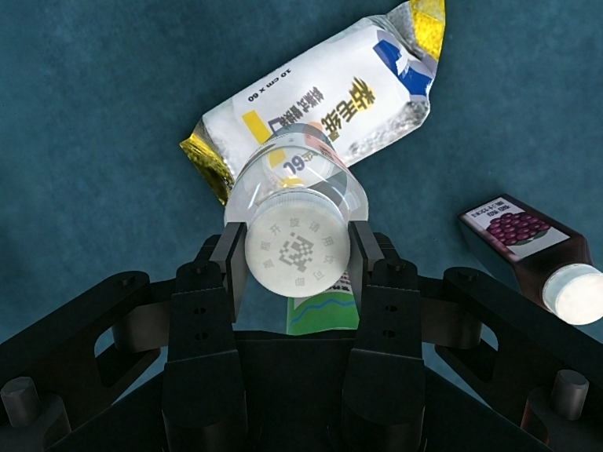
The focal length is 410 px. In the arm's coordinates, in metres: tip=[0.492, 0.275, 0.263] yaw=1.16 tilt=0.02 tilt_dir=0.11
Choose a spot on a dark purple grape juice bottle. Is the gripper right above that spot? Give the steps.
Dark purple grape juice bottle: pixel (531, 253)
Spot straight below the gripper: (296, 155)
Gap right in the image ~ 0.173 m
Gap up in the image ~ -0.067 m
Image right, in the arm's axes = (cos(yaw), sin(yaw)) = (cos(1.16), sin(1.16)) = (0.399, 0.917)
Image up, in the arm's axes = (-sin(yaw), cos(yaw)) = (-0.917, 0.399)
Move = gap right * image right + gap up * image up = 0.173 * (0.399, 0.917) + (-0.067) * (-0.917, 0.399) = (0.130, 0.132) m
Target = tip + move = (0.492, 0.275) + (0.130, 0.132) = (0.622, 0.407) m
Length of the move = sqrt(0.130**2 + 0.132**2) = 0.185 m
Lined up (within 0.02 m)? 0.185 >= 0.02, so no
